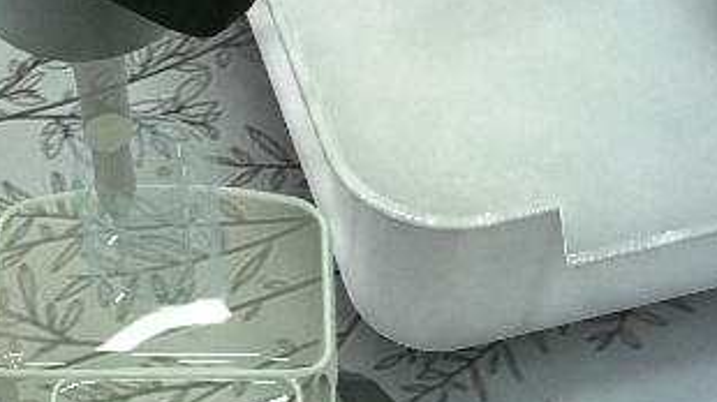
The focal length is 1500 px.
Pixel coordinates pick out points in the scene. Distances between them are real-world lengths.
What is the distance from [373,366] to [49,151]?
5.9cm

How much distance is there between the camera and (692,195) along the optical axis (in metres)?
0.216

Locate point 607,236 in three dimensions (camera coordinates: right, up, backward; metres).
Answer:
(0.034, -0.005, -0.211)

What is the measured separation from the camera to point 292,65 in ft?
0.594

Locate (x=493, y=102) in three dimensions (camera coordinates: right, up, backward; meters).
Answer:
(0.020, 0.014, -0.224)

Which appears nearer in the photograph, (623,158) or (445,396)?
(445,396)

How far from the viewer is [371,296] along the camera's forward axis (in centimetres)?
19.2

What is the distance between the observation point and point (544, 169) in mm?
217

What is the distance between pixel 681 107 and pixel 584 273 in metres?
0.050

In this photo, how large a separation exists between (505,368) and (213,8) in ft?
0.444

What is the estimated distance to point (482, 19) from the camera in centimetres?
23.4

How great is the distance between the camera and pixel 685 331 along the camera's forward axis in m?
0.206

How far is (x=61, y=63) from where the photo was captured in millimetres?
230

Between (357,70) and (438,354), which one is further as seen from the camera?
(357,70)

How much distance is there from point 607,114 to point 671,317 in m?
0.034

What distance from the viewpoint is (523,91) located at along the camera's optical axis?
22.6 centimetres

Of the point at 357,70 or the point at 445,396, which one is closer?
the point at 445,396
